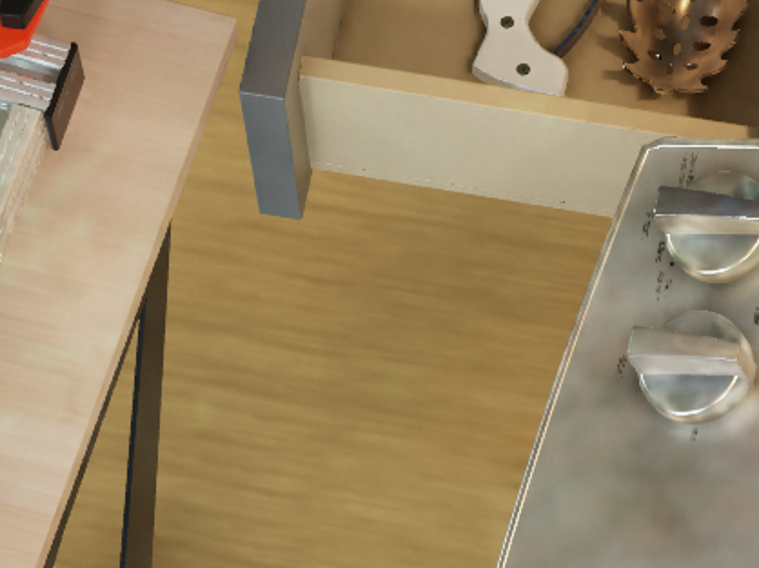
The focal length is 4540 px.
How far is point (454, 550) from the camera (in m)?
2.992
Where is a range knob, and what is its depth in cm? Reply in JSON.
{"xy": [703, 354], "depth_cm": 203.0}
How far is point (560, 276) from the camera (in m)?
3.062
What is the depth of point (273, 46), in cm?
220.7
